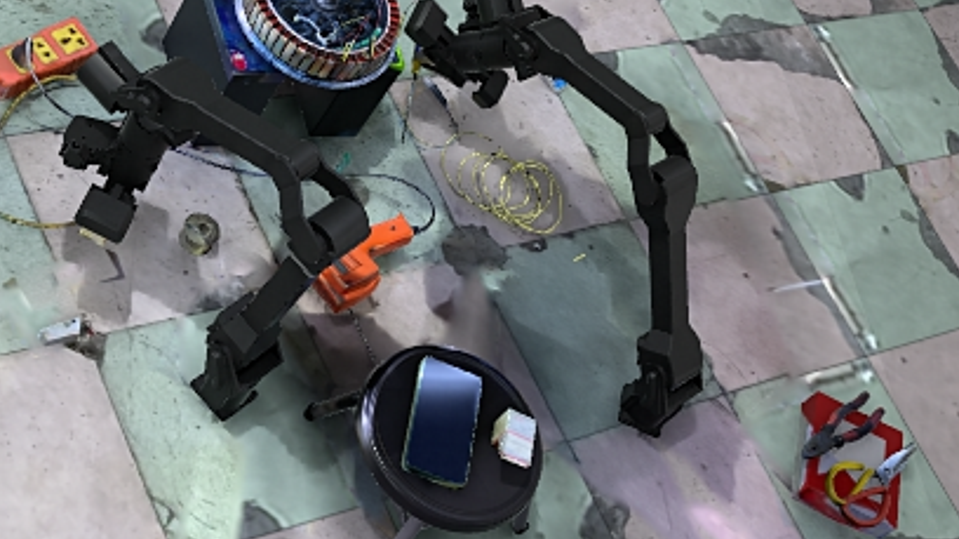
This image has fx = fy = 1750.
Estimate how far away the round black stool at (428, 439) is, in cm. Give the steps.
Real size: about 23.9 cm
Endpoints: (392, 355), (470, 533)
Size in pixels = sqrt((470 - 392)^2 + (533 - 355)^2) = 194 px
Depth = focal length * real size / size in pixels = 1750 * 23.9 / 194 = 215.6 cm
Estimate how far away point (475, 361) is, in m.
2.213
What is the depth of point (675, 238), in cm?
227.2
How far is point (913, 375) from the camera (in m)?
2.707
